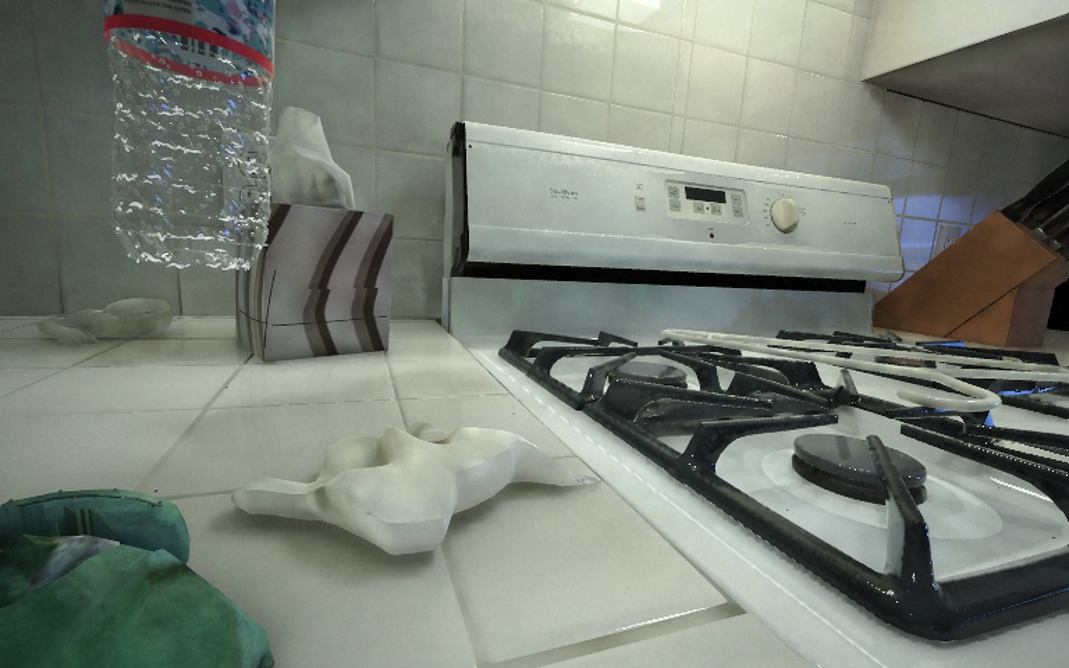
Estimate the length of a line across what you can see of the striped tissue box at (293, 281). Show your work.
Real span ≈ 14.2 cm
Edges: (235, 280), (391, 285)
Apparent span = √((391 - 235)² + (285 - 280)²) = 156 px
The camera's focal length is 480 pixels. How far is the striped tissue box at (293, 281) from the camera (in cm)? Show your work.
Depth = focal length × real span / apparent span = 480 × 14.2 / 156 = 43.7 cm
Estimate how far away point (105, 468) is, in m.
0.207
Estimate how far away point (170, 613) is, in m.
0.101
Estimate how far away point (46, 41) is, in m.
0.492
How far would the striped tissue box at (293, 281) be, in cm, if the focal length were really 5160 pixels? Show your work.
Depth = focal length × real span / apparent span = 5160 × 14.2 / 156 = 469.7 cm
